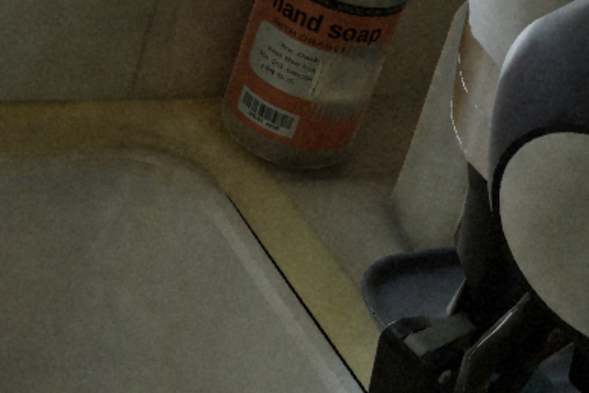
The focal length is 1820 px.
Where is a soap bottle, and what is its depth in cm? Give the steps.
Pixel: (310, 41)
Edge pixels: (250, 15), (382, 64)
Span in the image = √((382 - 250)² + (64 - 15)²) = 141 px
Physical span ≈ 7.2 cm
Depth = focal length × physical span / span in the image = 1820 × 7.2 / 141 = 92.9 cm
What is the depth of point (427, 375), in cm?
61.8
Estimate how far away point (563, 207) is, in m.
0.42
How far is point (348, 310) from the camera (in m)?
0.89
